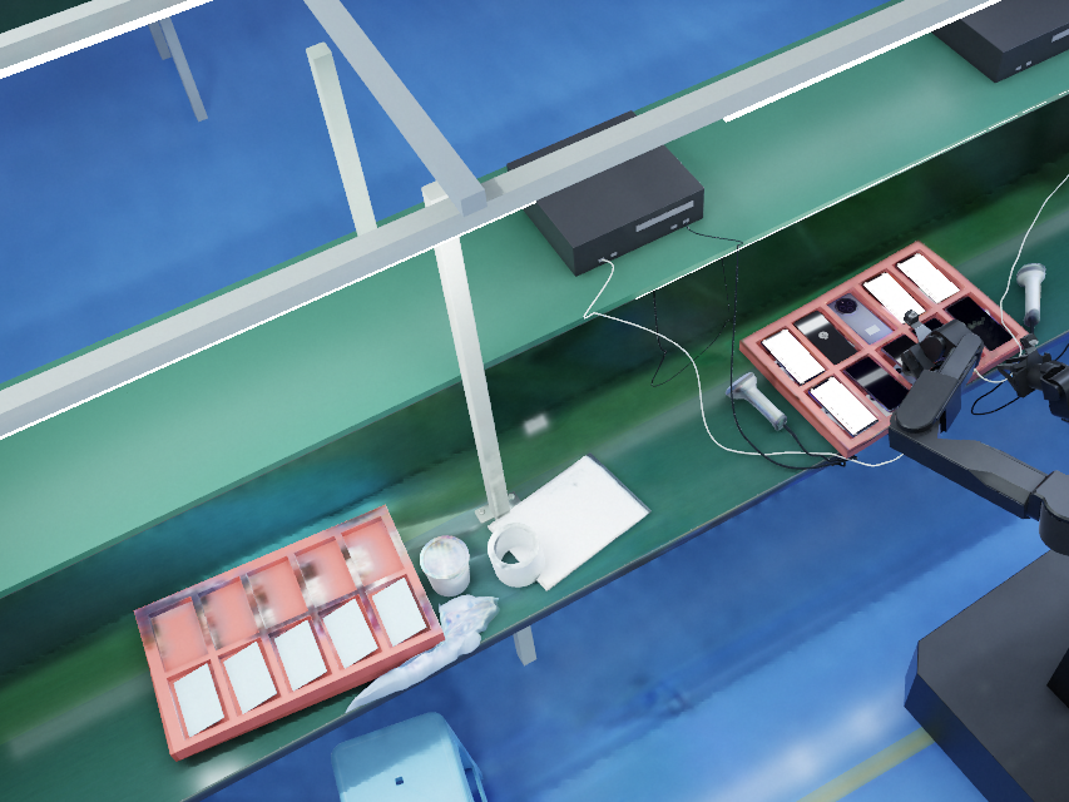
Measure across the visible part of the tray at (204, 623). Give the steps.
True size ~ 57.7 cm
Opposite edges: (155, 686), (414, 569)
Size in the image = sqrt((414 - 155)**2 + (686 - 569)**2) = 284 px
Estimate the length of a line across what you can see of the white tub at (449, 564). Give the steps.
True size ~ 13.1 cm
Opposite edges: (444, 536), (444, 596)
Size in the image = 596 - 536 = 60 px
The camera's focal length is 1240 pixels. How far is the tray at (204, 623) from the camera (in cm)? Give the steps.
Depth = focal length * true size / size in the image = 1240 * 57.7 / 284 = 251.9 cm
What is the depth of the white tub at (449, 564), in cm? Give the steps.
Depth = focal length * true size / size in the image = 1240 * 13.1 / 60 = 270.7 cm
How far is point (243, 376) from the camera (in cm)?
252.5
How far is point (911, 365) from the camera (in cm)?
284.6
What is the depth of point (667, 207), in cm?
260.8
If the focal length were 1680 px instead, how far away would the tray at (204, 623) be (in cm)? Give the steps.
Depth = focal length * true size / size in the image = 1680 * 57.7 / 284 = 341.3 cm
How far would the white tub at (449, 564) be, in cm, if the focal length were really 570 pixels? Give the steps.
Depth = focal length * true size / size in the image = 570 * 13.1 / 60 = 124.5 cm
